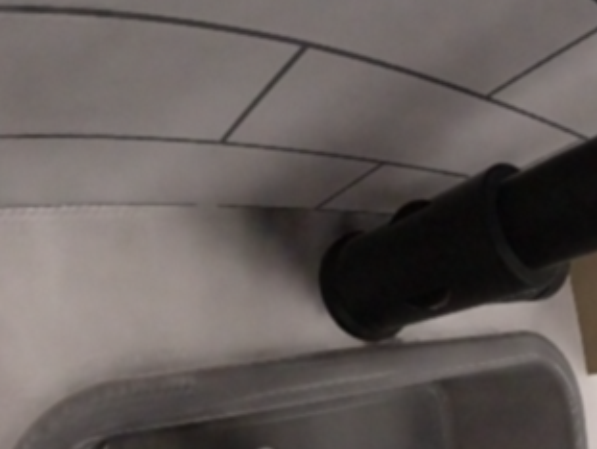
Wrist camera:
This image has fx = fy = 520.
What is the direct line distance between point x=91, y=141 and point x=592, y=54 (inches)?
4.2 inches
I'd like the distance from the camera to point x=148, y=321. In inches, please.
5.1 inches
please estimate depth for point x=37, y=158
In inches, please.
4.1 inches
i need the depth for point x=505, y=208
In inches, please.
4.4 inches
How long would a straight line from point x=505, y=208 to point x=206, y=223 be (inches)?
3.2 inches
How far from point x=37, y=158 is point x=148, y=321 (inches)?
2.0 inches
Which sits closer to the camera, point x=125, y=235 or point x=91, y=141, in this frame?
Point x=91, y=141
